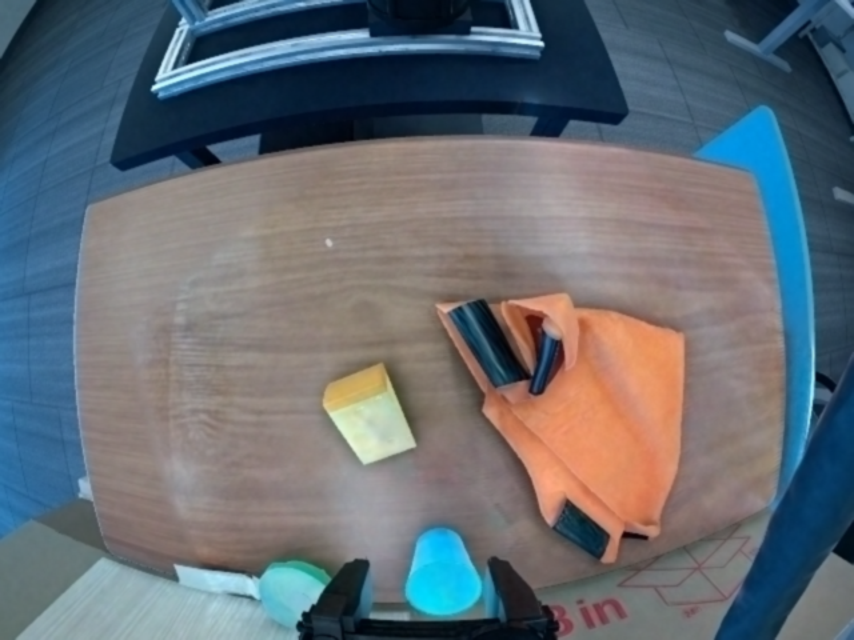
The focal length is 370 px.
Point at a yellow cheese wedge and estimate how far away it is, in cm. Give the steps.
Pixel: (371, 434)
Opposite edges: (338, 428), (398, 404)
Apparent size = √((398 − 338)² + (428 − 404)²) = 65 px
True size ≈ 3.9 cm
Distance = focal length × true size / apparent size = 370 × 3.9 / 65 = 22.2 cm
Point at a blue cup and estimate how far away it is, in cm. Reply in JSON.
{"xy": [431, 574], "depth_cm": 20.7}
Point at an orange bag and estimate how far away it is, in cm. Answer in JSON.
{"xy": [541, 376], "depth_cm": 20.1}
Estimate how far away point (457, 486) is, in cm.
22.7
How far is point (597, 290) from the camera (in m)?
0.238
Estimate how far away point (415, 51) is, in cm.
26.9
